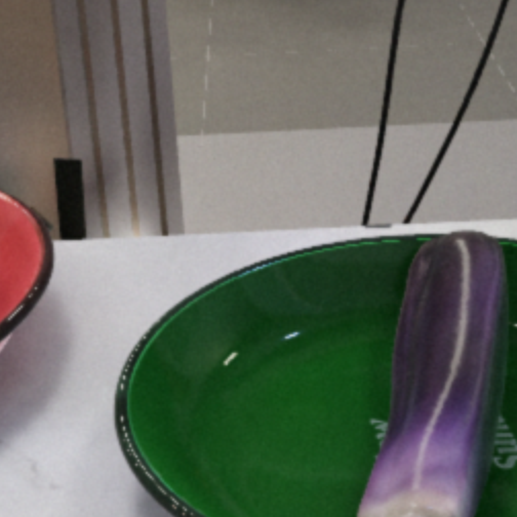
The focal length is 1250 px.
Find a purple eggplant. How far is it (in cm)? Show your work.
Pixel: (442, 374)
Edge pixels: (392, 396), (498, 418)
Size in pixels = sqrt((498 - 392)**2 + (418 - 396)**2) = 108 px
Actual size ~ 3.6 cm
Depth = focal length * actual size / size in pixels = 1250 * 3.6 / 108 = 41.7 cm
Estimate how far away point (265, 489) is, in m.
0.42
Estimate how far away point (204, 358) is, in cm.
48.0
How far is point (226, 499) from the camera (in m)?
0.42
